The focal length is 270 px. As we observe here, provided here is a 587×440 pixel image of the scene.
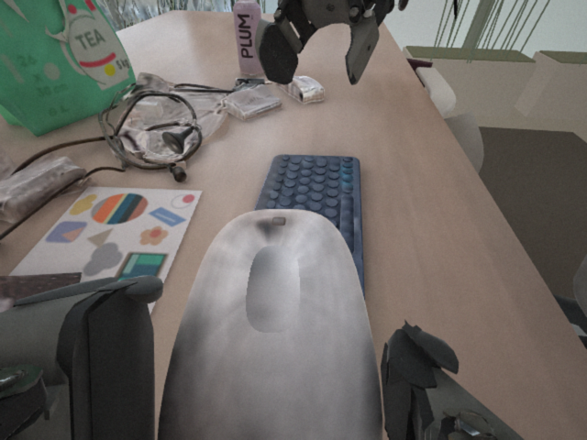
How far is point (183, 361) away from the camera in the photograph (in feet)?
0.25

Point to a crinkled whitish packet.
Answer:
[304,90]

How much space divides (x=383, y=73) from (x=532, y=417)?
0.74 m

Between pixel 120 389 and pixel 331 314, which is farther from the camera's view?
pixel 331 314

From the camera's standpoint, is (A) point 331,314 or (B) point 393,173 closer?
(A) point 331,314

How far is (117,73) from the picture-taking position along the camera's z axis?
1.782 ft

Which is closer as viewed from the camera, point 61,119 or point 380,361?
point 380,361

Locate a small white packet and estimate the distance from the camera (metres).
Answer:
[261,94], 0.552 metres

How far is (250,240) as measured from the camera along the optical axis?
0.10m

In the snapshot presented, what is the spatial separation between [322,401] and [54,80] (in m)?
0.61

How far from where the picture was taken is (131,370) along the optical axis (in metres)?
0.07

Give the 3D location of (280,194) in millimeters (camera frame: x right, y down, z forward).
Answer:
(-17, -32, 344)

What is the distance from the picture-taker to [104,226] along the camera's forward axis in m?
0.31

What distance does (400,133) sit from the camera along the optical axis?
0.49 meters

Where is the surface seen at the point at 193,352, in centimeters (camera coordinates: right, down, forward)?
(-2.8, 3.8, 7.7)

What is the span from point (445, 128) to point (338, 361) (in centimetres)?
54.2

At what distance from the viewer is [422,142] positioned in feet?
1.52

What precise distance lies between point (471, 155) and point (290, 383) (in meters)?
0.88

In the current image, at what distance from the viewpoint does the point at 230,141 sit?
458mm
